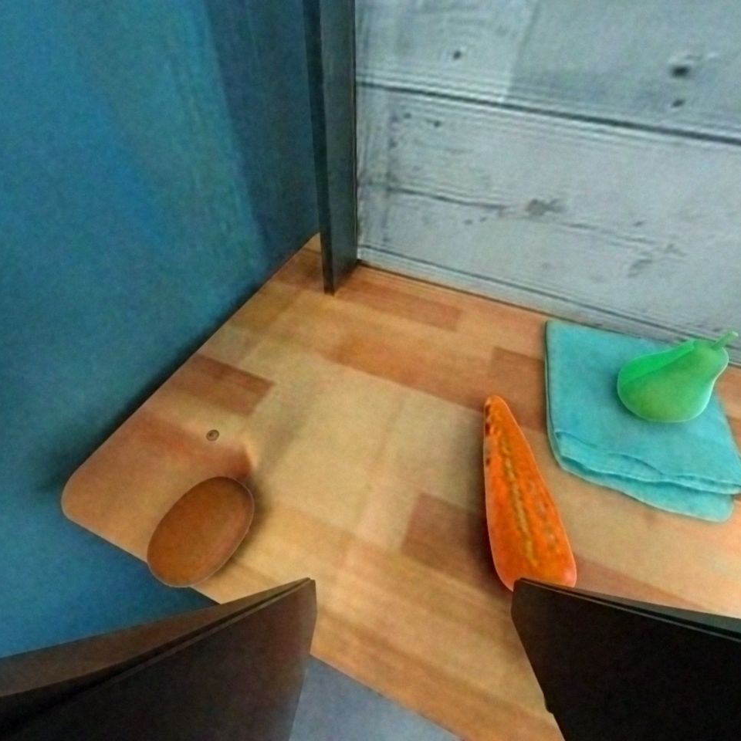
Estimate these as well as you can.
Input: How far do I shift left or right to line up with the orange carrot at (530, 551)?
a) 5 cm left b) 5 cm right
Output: b)
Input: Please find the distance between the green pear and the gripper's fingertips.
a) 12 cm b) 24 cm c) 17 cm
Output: c)
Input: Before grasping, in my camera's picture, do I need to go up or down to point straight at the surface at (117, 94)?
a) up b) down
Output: a)
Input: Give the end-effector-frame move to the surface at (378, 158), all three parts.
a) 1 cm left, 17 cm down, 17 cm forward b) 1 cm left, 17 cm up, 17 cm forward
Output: b)
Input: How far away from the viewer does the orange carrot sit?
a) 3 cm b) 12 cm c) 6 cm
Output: b)
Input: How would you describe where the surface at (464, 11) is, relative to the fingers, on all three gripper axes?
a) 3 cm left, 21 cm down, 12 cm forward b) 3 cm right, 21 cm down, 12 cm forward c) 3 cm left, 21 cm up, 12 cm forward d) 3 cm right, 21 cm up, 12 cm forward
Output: d)
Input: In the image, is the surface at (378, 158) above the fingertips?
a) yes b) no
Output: a)
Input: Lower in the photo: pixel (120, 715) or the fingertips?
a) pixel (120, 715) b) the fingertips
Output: a)
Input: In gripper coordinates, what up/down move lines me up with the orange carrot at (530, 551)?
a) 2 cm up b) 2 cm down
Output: b)
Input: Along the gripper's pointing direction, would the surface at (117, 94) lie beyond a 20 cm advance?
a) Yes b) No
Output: b)
